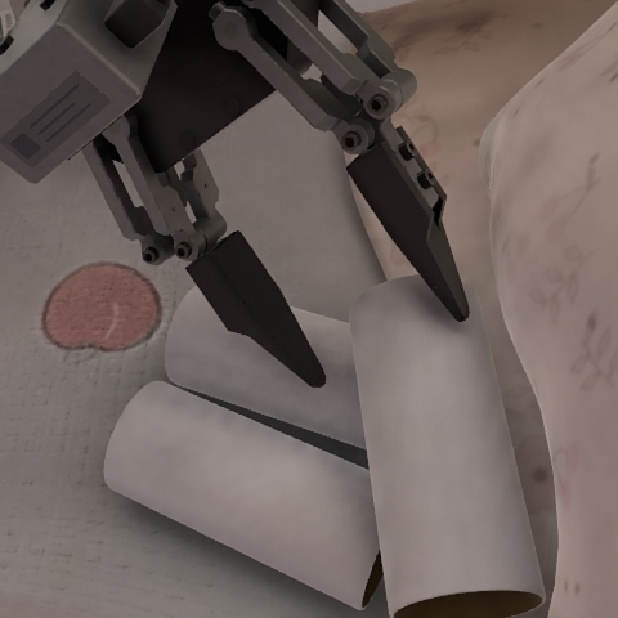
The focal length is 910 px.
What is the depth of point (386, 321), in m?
0.288
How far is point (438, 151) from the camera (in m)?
0.414
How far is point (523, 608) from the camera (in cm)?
26.9
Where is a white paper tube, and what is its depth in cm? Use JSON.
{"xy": [294, 513], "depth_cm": 29.7}
